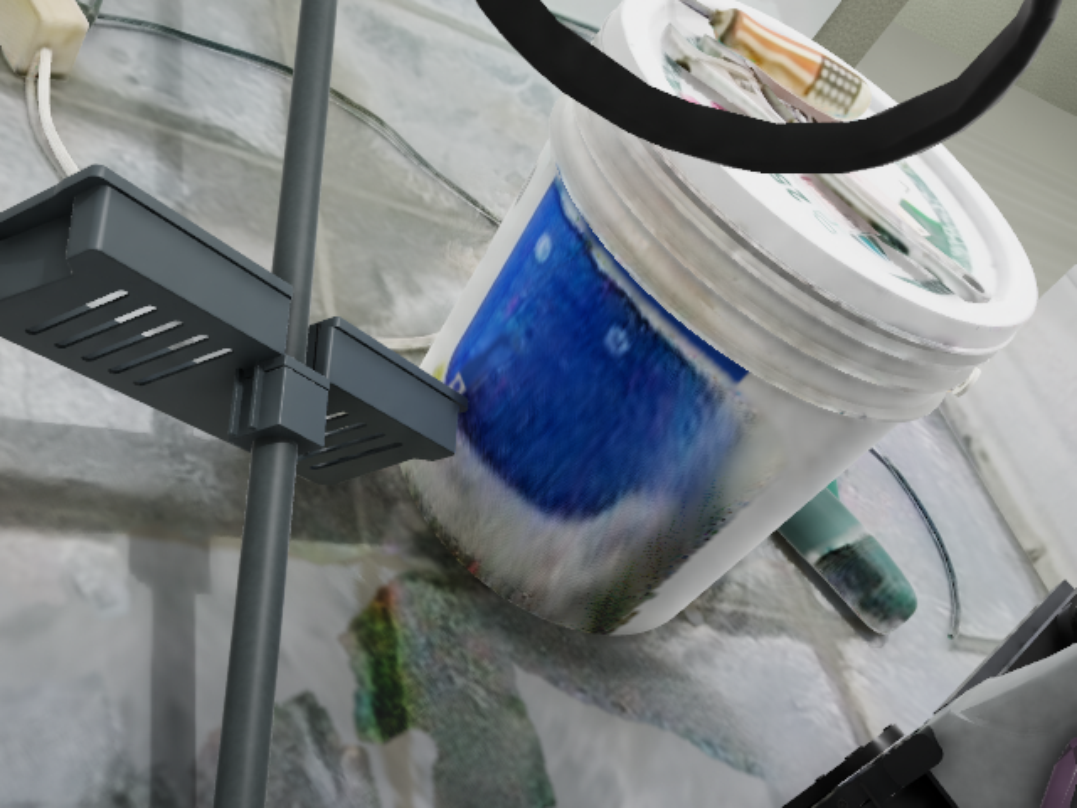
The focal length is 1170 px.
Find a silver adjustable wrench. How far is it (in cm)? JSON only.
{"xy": [923, 249], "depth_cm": 65.6}
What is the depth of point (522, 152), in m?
1.252
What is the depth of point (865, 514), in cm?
111.2
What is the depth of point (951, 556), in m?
1.143
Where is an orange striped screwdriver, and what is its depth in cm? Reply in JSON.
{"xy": [815, 90], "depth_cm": 74.8}
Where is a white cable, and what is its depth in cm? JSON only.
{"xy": [54, 143], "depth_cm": 84.5}
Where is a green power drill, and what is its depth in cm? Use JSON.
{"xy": [882, 603], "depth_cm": 95.0}
